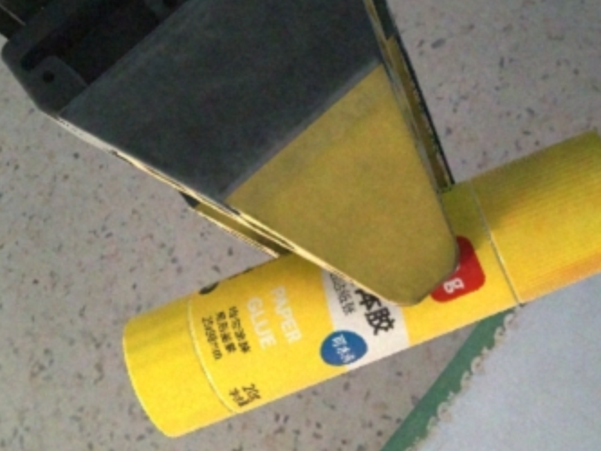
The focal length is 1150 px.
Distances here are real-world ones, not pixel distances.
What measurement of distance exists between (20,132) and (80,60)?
0.253m

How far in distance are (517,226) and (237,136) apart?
0.170 feet

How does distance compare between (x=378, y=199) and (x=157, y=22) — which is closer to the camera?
(x=378, y=199)

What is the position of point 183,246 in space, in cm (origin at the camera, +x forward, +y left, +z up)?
(40.4, 4.1, -0.7)

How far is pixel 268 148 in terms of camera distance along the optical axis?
18.9 cm

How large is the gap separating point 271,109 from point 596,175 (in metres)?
0.058

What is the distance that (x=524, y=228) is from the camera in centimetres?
20.0

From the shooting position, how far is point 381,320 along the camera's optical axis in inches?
8.14

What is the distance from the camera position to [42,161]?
1.471 feet

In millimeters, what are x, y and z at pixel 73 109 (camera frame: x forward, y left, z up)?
(200, 39, 20)

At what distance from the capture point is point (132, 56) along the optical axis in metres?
0.199

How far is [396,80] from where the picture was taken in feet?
0.662

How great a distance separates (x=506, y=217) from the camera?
0.661ft

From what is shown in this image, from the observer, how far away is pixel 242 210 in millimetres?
188

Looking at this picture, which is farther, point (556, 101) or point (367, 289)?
point (556, 101)

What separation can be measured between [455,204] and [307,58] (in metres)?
0.039

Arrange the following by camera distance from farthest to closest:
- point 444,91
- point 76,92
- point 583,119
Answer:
1. point 444,91
2. point 583,119
3. point 76,92
